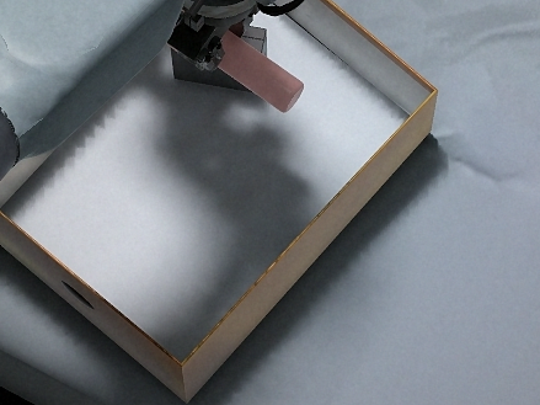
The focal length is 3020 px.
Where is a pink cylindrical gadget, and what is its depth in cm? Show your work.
Location: (266, 86)
Endpoints: (246, 87), (267, 58)
Apparent size = √((267 − 246)² + (87 − 58)²) = 36 px
Real size ≈ 2.6 cm
Depth = focal length × real size ÷ apparent size = 3020 × 2.6 ÷ 36 = 218.1 cm
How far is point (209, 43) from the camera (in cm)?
211.7
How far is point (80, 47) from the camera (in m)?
1.790
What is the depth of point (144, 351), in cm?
225.7
